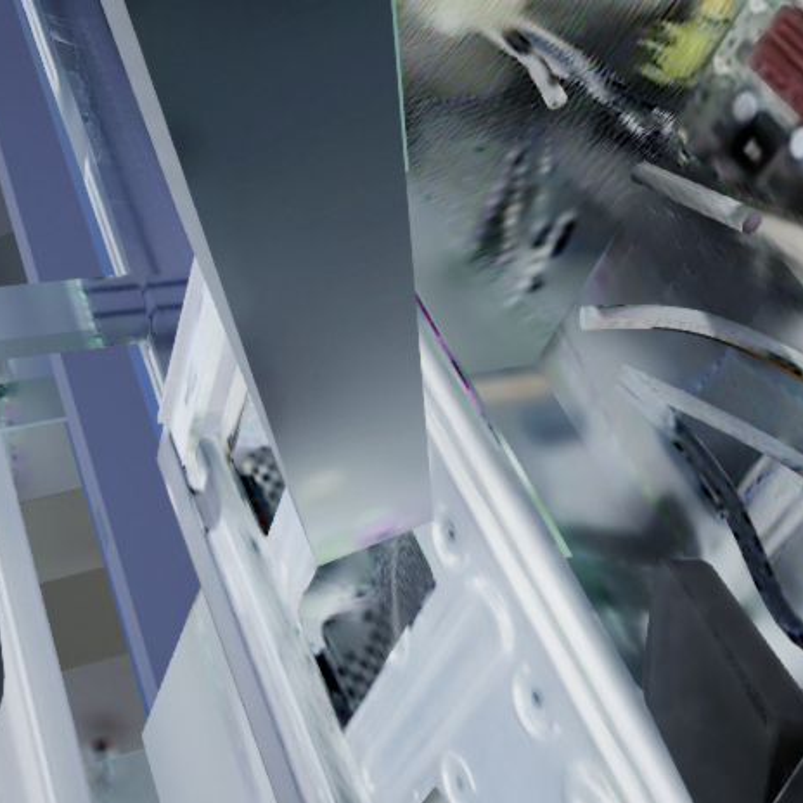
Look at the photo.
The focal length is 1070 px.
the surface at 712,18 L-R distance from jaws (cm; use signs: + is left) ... -10.9
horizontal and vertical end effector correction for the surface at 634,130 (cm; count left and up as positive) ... [-9.9, +4.1]
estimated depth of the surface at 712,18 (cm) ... 29.6
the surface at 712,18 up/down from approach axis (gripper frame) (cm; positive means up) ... +7.4
